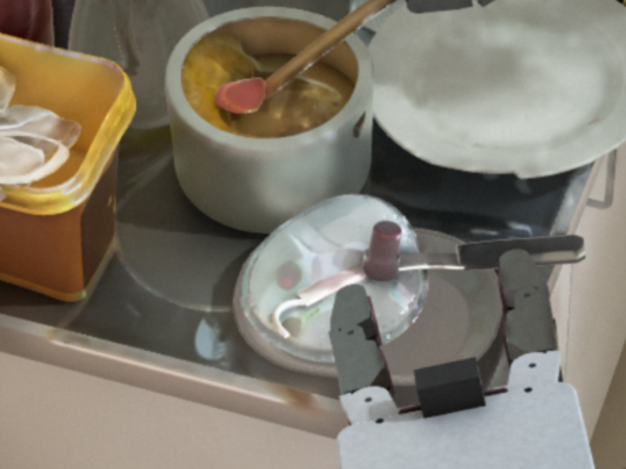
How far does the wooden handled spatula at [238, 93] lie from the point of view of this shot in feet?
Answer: 6.9 feet
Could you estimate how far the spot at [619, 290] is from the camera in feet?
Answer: 9.1 feet
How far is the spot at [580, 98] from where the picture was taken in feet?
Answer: 7.1 feet
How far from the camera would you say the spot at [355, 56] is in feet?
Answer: 6.9 feet
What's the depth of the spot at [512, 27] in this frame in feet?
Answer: 7.3 feet
